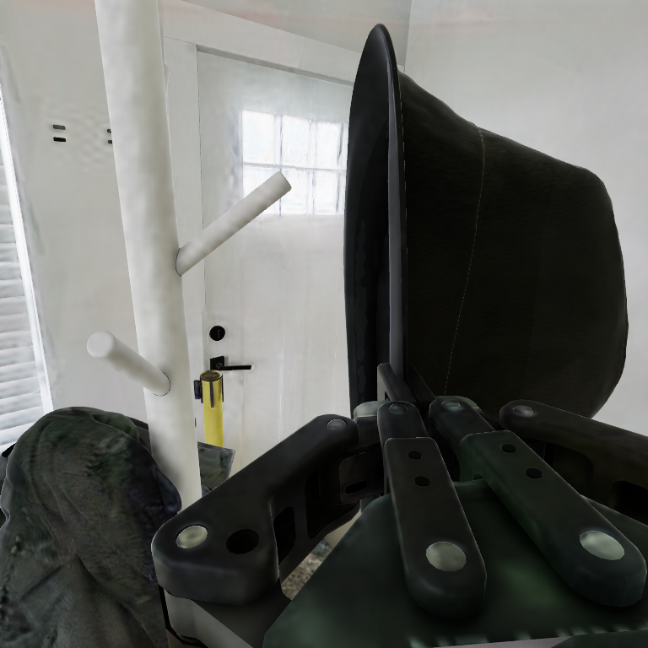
the white coat stand at (146, 153) depth (centimeters) = 30.7
camera-to-surface at (578, 300) distance (centimeters) = 19.8
camera range to the surface at (50, 13) (centimeters) = 120.0
